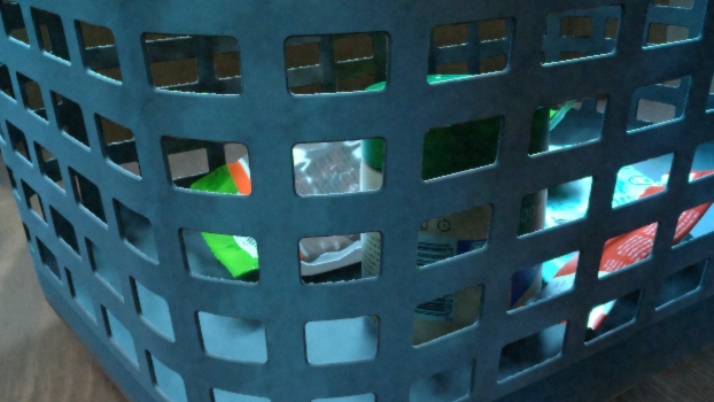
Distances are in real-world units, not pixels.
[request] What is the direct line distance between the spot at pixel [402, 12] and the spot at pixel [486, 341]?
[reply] Approx. 0.096 m
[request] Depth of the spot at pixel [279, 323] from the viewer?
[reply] Approx. 0.194 m
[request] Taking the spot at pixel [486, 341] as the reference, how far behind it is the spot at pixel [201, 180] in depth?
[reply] Approx. 0.176 m
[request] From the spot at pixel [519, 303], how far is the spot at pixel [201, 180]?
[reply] Approx. 0.177 m
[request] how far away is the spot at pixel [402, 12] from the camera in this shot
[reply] Approx. 0.166 m
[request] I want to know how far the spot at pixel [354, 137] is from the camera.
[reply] Approx. 0.175 m
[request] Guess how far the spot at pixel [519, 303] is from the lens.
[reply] Approx. 0.286 m
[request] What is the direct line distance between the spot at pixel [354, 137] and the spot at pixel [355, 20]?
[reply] Approx. 0.025 m
